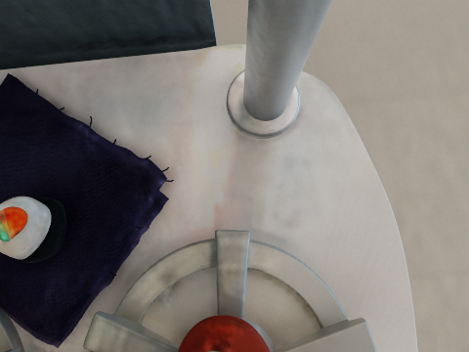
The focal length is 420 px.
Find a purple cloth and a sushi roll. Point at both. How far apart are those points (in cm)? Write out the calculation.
Purple cloth: at (106, 221), depth ≈ 22.3 cm
Sushi roll: at (19, 219), depth ≈ 19.4 cm
Gap in the image plane ≈ 3.2 cm
Depth gap = 22.3 - 19.4 = 2.9 cm
Total distance = √(gap in the image plane² + depth gap²) = √(3.2² + 2.9²) = 4.3 cm
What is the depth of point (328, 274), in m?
0.22
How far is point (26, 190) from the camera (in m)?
0.23
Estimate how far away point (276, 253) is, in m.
0.22
